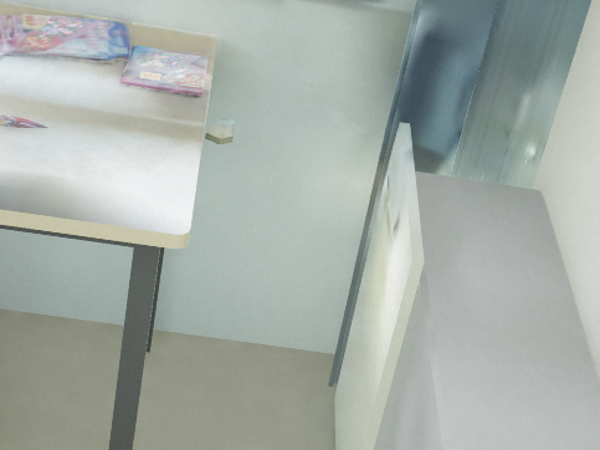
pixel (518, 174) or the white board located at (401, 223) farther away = Pixel (518, 174).
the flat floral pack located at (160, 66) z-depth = 8 ft.
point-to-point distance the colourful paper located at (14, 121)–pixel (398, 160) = 2 ft.
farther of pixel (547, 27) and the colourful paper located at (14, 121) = Pixel (547, 27).
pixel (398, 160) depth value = 8 ft.
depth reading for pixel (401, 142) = 8 ft.
